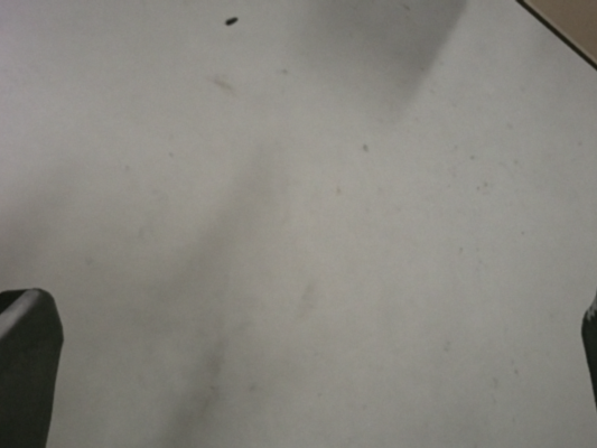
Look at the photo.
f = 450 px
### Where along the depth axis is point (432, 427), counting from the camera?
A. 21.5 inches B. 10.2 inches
B.

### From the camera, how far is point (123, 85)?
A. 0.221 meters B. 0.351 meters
A.

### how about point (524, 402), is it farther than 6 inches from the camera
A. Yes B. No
A.

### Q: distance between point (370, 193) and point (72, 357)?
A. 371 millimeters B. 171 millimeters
B.

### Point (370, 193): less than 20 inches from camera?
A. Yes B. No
A.

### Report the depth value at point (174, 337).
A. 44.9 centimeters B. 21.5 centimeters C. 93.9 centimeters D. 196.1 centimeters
B.

